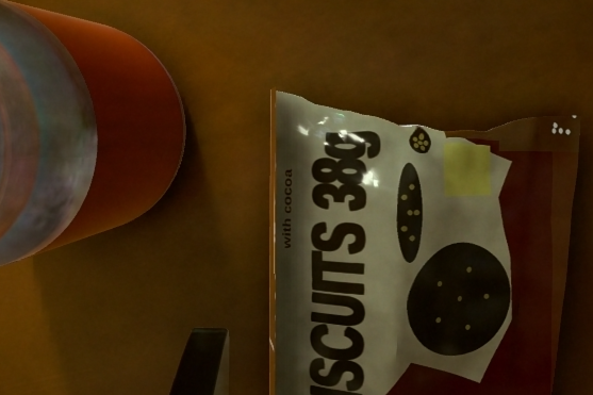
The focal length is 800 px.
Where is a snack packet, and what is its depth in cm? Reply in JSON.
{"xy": [423, 283], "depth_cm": 17.2}
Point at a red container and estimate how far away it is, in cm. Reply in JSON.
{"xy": [96, 170], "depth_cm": 15.5}
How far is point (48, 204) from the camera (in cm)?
14.6
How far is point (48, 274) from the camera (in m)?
0.220
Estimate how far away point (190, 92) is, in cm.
20.7
